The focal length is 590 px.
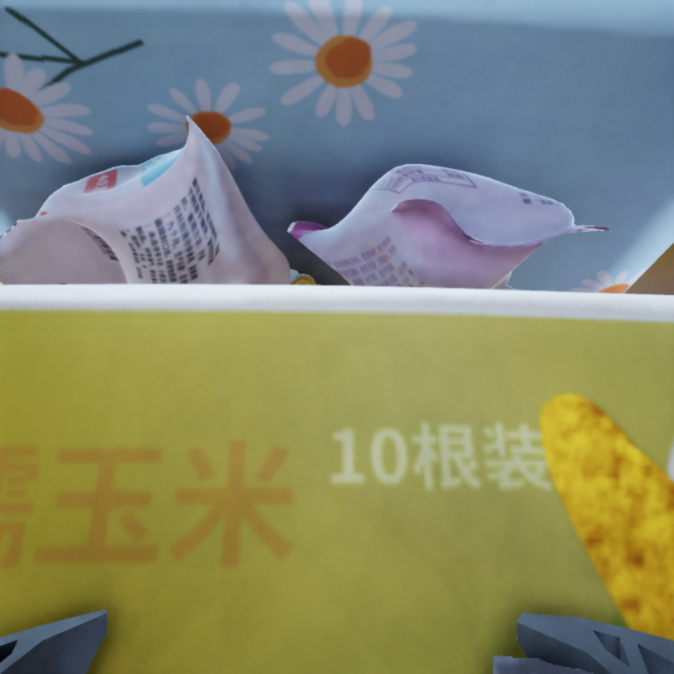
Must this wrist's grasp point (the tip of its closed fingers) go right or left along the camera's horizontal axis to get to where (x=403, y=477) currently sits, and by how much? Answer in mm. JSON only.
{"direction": "right", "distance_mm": 20}

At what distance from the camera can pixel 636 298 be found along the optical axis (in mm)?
153

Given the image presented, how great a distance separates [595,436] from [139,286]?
0.115m

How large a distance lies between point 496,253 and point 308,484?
0.398ft

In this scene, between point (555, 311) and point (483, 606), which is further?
point (555, 311)

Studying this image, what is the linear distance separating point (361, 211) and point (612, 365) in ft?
0.389

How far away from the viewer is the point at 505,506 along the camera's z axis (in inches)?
5.04

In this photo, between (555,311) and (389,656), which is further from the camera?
(555,311)

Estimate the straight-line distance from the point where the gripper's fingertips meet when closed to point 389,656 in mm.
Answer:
16

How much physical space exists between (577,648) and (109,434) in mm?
101

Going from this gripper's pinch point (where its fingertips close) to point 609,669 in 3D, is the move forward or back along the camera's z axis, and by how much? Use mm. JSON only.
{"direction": "back", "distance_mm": 30}

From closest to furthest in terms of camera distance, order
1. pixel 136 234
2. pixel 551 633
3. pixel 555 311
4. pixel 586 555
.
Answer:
pixel 551 633
pixel 586 555
pixel 555 311
pixel 136 234

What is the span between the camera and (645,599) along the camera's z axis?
0.122 meters

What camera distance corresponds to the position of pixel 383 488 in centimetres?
12.8

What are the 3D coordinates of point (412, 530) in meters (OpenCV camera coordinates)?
(0.016, 0.041, 0.125)

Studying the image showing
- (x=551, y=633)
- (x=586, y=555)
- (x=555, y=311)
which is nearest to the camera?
(x=551, y=633)

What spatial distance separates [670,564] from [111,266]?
0.748 ft

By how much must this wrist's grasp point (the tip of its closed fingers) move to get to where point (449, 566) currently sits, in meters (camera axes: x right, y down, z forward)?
(0.029, -0.014, 0.009)

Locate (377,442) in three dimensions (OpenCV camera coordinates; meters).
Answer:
(0.009, 0.024, 0.132)

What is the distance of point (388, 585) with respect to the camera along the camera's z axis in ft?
0.395

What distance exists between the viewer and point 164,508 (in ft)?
0.414

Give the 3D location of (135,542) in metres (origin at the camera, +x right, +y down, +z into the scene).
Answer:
(-0.042, 0.043, 0.124)

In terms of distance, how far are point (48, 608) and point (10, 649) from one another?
2.3 centimetres

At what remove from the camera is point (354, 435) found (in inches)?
5.23

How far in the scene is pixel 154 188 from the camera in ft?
0.705

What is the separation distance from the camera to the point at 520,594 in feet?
0.396
